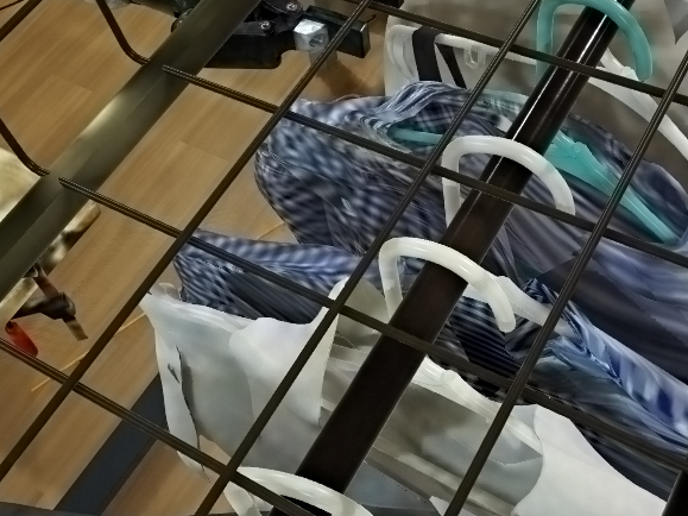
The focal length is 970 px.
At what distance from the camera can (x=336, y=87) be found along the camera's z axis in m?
2.37

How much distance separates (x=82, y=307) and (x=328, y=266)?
1691mm

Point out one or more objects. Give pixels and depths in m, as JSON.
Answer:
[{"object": "teal clothes hanger", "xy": [635, 33], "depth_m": 0.393}]

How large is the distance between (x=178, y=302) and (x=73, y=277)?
1.68 m

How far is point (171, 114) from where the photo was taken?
2.39m

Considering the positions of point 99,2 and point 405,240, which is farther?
point 405,240

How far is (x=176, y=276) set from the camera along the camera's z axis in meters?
2.12

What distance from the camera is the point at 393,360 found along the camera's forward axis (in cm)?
32.3

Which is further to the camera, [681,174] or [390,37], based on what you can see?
[681,174]

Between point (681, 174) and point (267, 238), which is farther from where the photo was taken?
point (267, 238)

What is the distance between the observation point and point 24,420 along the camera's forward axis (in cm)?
196.8

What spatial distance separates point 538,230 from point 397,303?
0.27 meters

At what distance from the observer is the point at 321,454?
30.8 cm

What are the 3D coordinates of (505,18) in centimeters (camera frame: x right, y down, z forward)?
(11.9, -17.6, 70.7)

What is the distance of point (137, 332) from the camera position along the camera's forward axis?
205.1cm

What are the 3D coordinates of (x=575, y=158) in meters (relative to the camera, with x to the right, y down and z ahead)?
(0.115, -0.049, 0.481)

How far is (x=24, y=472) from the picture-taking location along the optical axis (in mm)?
1905

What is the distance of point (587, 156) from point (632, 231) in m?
0.10
